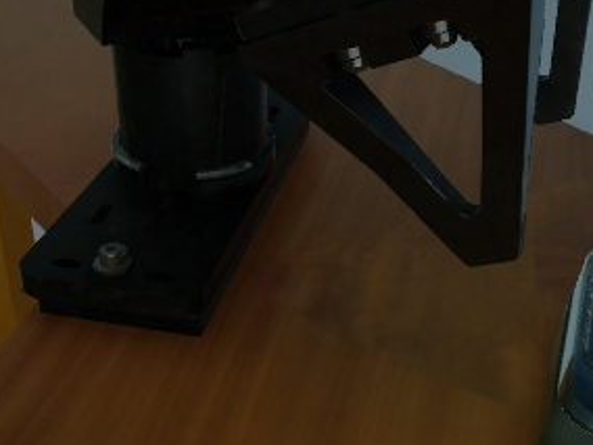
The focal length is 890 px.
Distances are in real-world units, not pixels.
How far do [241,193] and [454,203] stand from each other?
0.534 feet

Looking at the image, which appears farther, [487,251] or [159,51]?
[159,51]

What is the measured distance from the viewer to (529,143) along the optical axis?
205mm

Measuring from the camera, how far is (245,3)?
1.068 feet

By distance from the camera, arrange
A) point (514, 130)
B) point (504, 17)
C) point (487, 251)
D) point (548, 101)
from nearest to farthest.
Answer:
1. point (504, 17)
2. point (514, 130)
3. point (487, 251)
4. point (548, 101)

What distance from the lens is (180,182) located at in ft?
1.201

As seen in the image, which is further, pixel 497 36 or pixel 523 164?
pixel 523 164

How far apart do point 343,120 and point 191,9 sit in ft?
0.426

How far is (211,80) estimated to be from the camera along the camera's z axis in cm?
34.5

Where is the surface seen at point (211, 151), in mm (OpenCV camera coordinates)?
(-34, -29, 360)

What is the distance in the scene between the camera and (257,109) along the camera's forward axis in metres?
0.368

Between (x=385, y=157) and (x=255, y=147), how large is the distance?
0.546ft

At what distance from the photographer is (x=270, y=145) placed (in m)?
0.387

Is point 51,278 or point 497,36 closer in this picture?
point 497,36

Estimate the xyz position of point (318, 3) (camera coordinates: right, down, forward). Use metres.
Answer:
(0.005, -0.046, 0.188)

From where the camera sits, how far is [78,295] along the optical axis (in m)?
0.316

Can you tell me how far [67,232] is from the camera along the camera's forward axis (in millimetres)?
341

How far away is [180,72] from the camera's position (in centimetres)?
34.1

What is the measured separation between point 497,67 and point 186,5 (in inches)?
6.16

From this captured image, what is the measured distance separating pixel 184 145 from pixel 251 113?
0.030 meters

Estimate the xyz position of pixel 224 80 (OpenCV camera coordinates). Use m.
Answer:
(-0.028, -0.055, 0.347)

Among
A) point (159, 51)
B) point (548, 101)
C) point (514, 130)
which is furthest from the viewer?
point (159, 51)

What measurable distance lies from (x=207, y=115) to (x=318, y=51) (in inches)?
6.38
